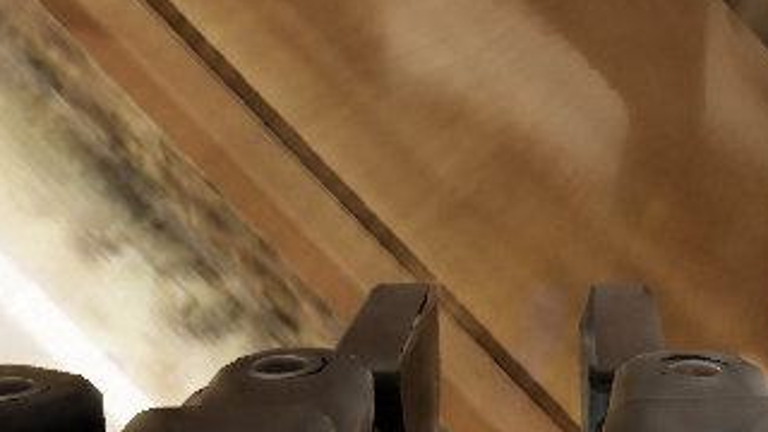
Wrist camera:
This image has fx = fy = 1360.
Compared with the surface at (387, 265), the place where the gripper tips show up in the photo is lower.
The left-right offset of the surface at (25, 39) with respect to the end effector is 7 centimetres to the left.
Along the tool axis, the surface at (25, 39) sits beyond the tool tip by 5 centimetres.
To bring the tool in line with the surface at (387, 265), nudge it left.
